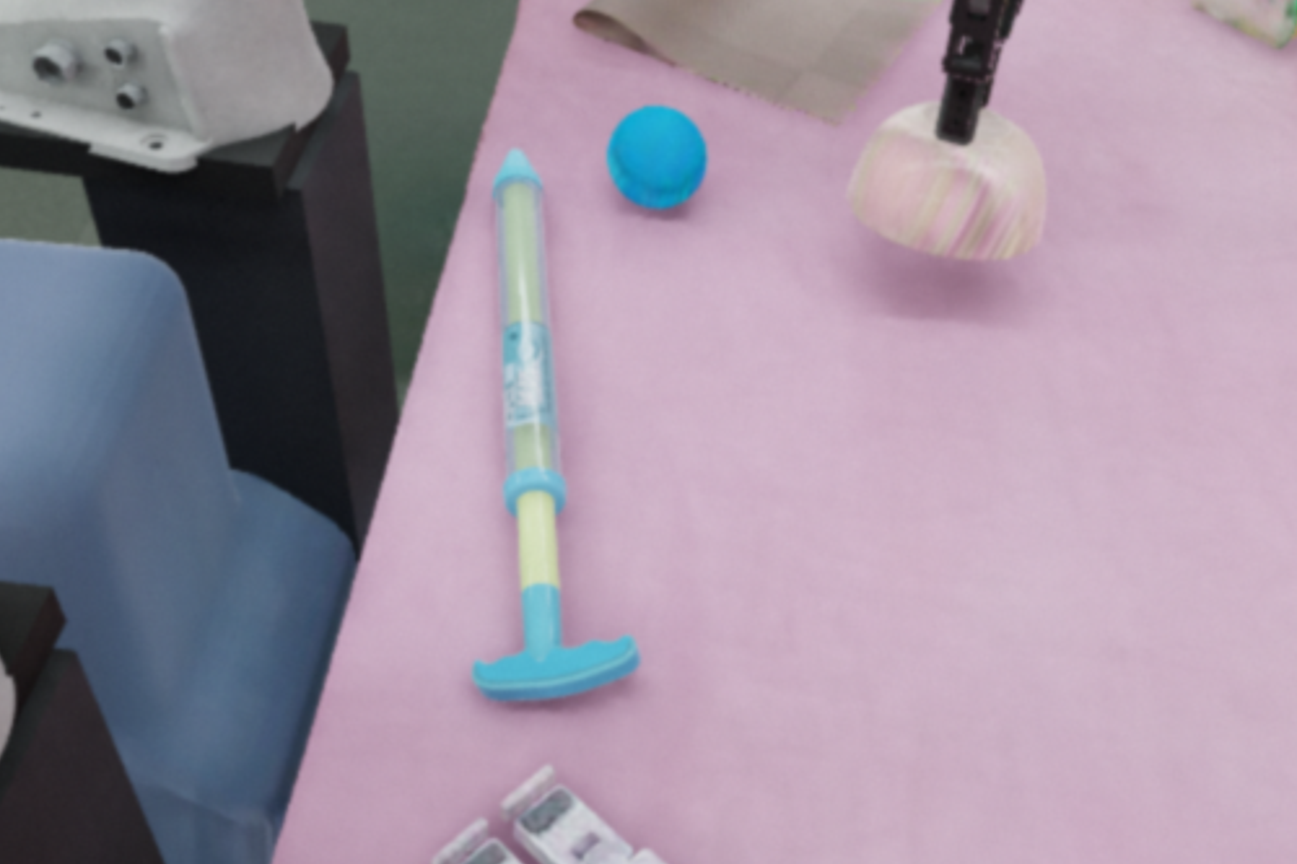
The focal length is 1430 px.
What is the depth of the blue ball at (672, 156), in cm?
88.3
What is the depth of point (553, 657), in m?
0.65
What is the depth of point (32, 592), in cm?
64.4
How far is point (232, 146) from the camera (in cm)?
88.3
